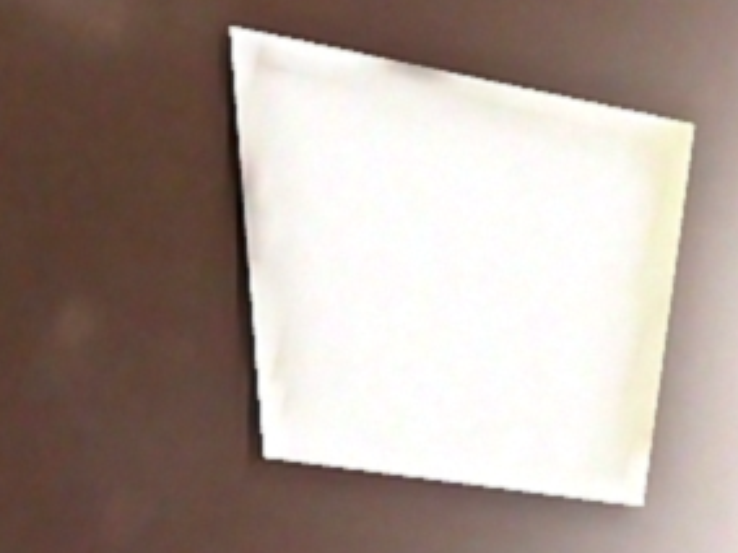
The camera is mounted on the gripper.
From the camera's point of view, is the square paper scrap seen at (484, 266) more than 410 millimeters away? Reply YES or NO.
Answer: NO.
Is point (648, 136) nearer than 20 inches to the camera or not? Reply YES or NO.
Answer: YES.
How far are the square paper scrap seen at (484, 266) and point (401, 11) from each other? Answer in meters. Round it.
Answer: About 0.04 meters, straight-line.
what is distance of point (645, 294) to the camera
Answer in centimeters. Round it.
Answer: About 24 centimeters.
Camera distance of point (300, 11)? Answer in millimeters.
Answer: 239 millimeters, roughly.
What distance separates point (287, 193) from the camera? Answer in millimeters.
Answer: Roughly 235 millimeters.
